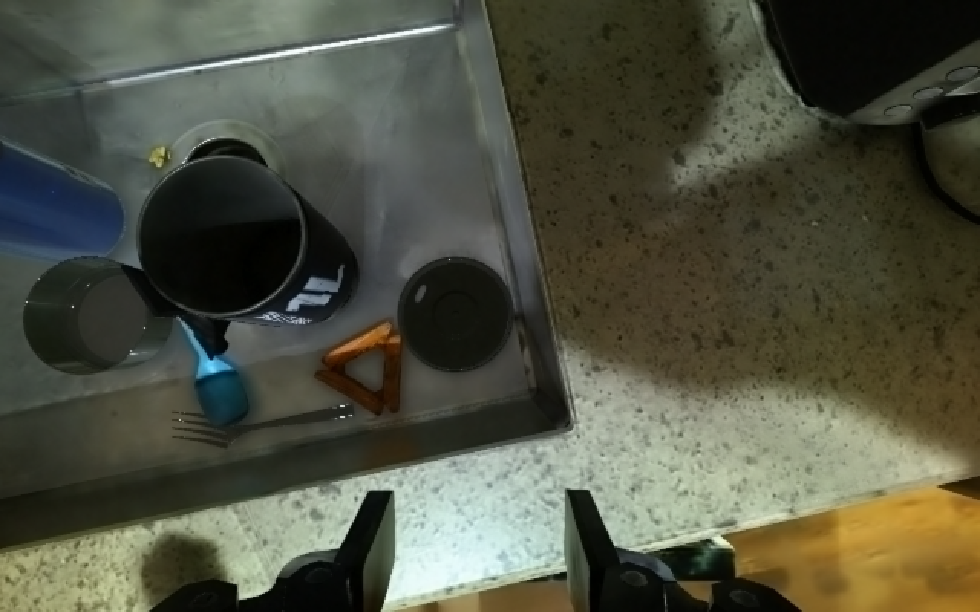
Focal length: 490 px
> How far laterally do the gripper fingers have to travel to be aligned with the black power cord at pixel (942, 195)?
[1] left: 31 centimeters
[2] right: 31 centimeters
[2]
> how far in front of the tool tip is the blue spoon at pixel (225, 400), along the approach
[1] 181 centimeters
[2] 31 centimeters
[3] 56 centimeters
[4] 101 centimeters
[2]
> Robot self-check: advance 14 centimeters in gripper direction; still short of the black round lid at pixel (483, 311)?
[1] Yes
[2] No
[1]
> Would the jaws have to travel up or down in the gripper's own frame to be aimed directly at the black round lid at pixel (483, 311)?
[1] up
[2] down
[1]
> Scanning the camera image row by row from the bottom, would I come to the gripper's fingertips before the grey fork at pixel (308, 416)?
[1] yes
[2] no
[1]
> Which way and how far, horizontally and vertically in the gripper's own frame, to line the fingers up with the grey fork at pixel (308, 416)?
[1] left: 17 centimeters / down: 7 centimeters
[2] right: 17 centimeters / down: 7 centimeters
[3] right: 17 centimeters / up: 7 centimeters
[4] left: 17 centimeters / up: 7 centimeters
[1]
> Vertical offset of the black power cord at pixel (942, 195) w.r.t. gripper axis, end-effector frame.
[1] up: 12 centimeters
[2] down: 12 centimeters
[1]
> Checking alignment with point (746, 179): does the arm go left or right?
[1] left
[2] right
[2]
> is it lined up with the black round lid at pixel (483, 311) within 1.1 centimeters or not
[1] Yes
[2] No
[2]
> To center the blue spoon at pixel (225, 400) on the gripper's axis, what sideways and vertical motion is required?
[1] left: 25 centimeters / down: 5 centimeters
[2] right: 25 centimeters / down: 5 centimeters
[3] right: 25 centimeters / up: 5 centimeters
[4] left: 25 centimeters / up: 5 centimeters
[1]
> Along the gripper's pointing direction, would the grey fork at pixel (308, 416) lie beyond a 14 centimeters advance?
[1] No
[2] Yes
[2]
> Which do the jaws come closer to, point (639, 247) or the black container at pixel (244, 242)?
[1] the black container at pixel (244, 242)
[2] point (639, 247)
[2]
